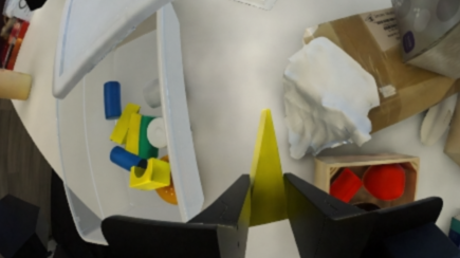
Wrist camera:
Question: What is the separation between the fingertips and the blue block at x=112, y=103? A rough figure will do.
Answer: Around 28 cm

Question: From the fingertips, how far forward (along the gripper axis) is the cardboard box at x=378, y=32? A rough figure will do.
Answer: Around 13 cm

Question: In which direction and by how much should the end effector translate sideways to align with the cardboard box at x=378, y=32? A rough figure will do.
Answer: Right: 16 cm

